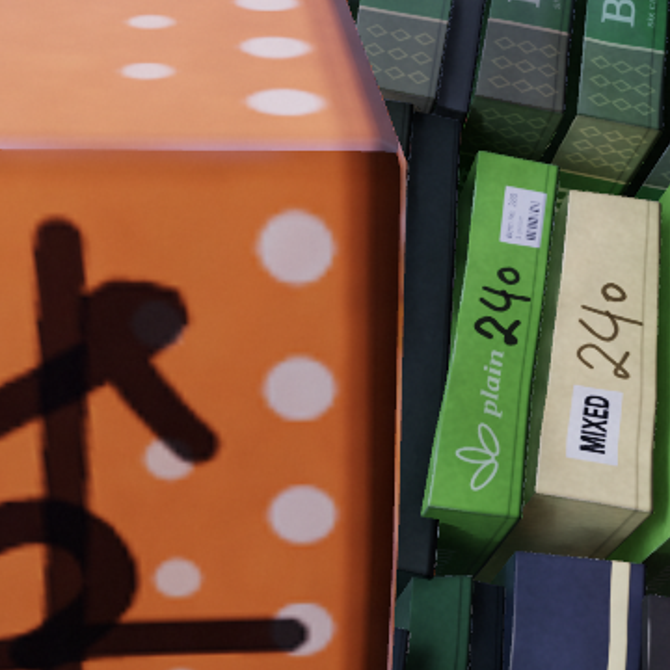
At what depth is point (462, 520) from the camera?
1.191 feet

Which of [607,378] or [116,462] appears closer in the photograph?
[116,462]

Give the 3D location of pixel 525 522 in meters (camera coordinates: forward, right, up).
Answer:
(0.383, 0.051, -0.050)

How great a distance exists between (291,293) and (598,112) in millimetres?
383

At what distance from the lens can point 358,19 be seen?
42.3cm

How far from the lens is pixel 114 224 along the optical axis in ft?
0.160

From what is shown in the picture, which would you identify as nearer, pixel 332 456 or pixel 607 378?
pixel 332 456

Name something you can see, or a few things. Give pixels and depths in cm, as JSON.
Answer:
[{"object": "box", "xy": [490, 254], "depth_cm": 40.1}]

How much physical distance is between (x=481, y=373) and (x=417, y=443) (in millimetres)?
27

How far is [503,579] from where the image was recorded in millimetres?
372

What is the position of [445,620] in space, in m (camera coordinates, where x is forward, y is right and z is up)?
(0.355, 0.028, -0.072)

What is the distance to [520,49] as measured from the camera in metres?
0.426

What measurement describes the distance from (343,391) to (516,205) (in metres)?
0.365

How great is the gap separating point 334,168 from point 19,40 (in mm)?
17

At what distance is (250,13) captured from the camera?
0.061 meters

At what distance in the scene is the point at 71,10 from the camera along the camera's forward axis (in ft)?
0.201

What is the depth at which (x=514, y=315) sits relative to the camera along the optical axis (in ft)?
1.284
